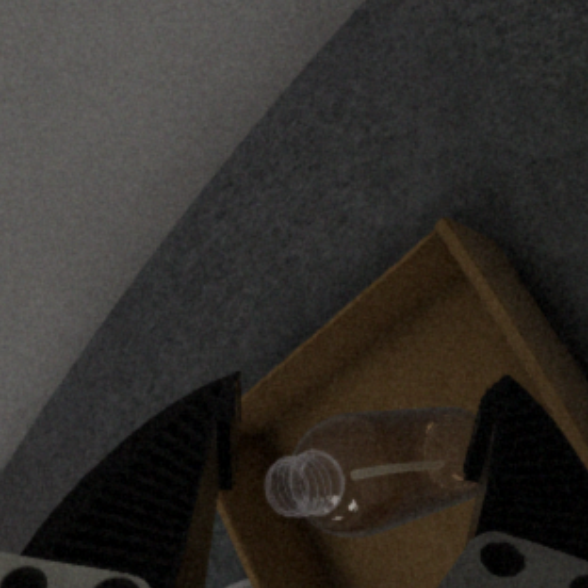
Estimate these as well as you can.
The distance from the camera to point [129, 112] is thirty centimetres.
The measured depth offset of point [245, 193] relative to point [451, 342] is nine centimetres.
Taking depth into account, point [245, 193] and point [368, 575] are twenty centimetres apart.
